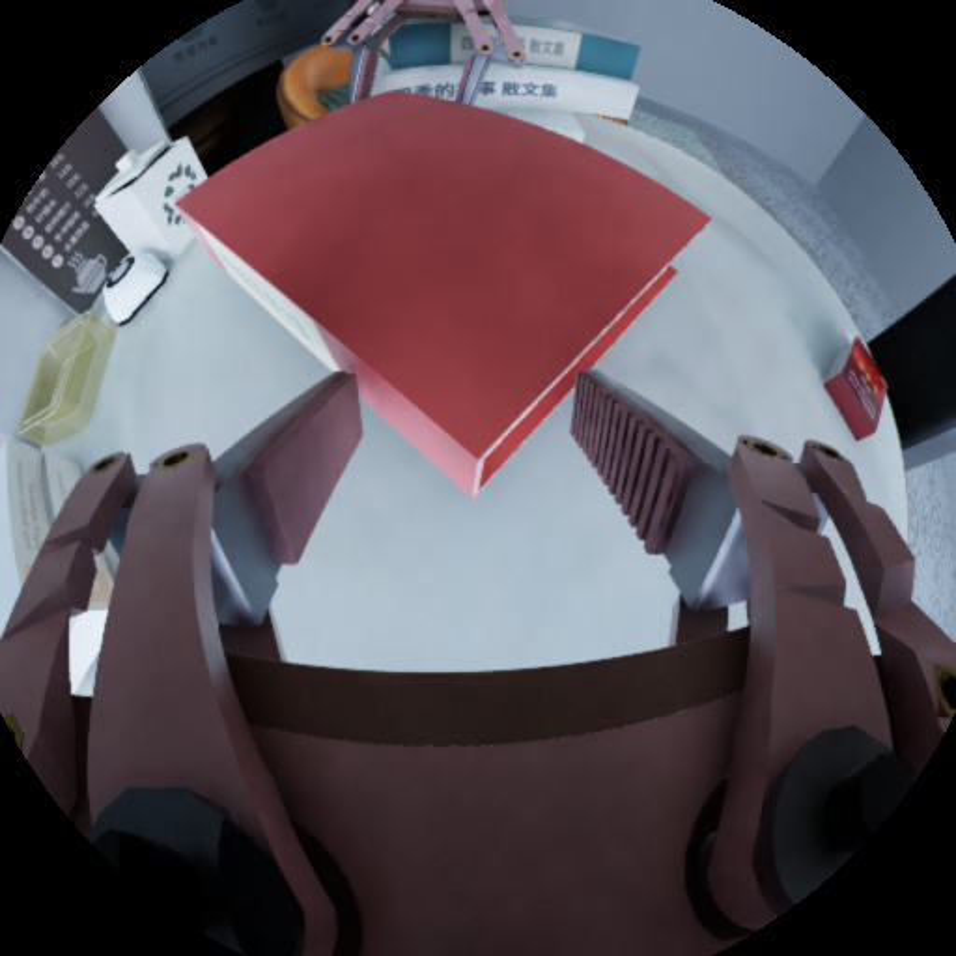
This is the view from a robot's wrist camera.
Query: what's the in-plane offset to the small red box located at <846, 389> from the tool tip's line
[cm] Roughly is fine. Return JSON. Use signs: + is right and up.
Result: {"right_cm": 27, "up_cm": 1}
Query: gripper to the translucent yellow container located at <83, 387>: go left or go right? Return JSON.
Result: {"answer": "left"}
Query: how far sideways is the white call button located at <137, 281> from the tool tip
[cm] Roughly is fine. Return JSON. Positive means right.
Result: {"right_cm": -25}
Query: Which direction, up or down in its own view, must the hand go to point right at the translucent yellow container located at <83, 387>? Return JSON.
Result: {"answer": "up"}
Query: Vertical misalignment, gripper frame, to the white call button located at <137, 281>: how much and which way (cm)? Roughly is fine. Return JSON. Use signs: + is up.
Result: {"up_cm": 8}
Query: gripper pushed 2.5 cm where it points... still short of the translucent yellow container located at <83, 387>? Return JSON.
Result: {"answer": true}
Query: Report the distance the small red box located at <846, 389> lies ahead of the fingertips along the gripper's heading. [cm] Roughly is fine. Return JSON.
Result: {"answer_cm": 6}
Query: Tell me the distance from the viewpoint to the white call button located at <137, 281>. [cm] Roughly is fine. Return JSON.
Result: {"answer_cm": 16}
